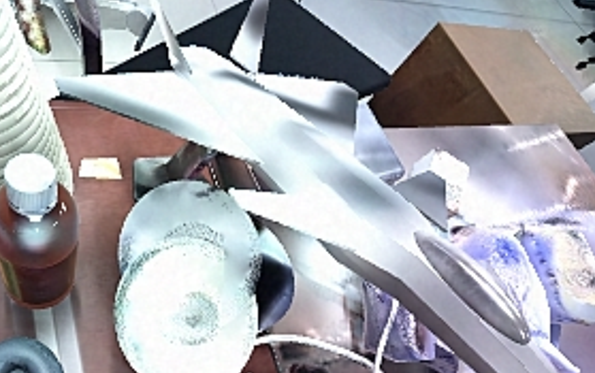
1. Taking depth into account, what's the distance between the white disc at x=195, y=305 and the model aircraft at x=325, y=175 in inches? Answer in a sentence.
From the white disc at x=195, y=305 to the model aircraft at x=325, y=175 it is 5.9 in.
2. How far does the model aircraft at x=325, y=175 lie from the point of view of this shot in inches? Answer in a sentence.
The distance from the camera to the model aircraft at x=325, y=175 is 8.5 in.
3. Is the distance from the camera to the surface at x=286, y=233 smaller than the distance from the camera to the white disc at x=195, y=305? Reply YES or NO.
NO
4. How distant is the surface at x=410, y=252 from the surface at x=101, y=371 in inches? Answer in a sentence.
The vector from the surface at x=101, y=371 to the surface at x=410, y=252 has a length of 11.0 in.
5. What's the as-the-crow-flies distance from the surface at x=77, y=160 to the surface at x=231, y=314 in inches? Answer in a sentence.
The surface at x=77, y=160 and the surface at x=231, y=314 are 9.8 in apart.
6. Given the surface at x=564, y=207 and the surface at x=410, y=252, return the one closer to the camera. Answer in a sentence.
In the comparison between the surface at x=564, y=207 and the surface at x=410, y=252, the closer to the camera is the surface at x=410, y=252.
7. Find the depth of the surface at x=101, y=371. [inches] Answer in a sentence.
The camera is separated from the surface at x=101, y=371 by 12.0 in.
